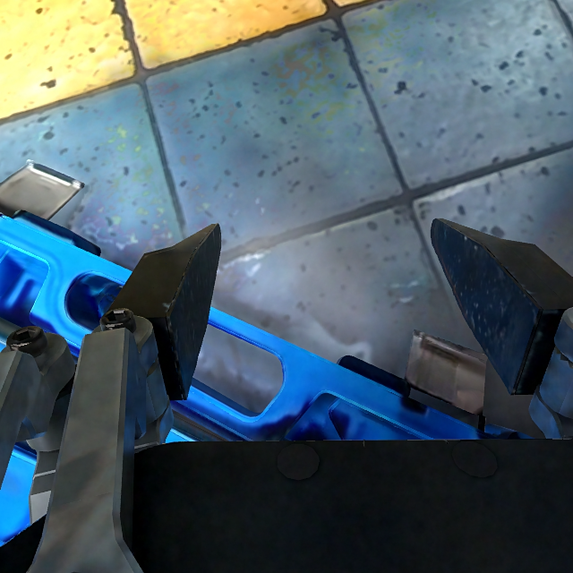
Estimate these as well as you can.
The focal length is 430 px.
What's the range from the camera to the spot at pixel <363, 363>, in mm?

234 mm

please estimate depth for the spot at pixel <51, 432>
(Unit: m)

0.068 m

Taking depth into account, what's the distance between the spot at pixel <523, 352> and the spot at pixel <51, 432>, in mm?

83 mm

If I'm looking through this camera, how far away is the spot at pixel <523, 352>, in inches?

3.1 in

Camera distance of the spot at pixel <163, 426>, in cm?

7.7 cm

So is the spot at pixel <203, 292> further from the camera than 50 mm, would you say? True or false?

true

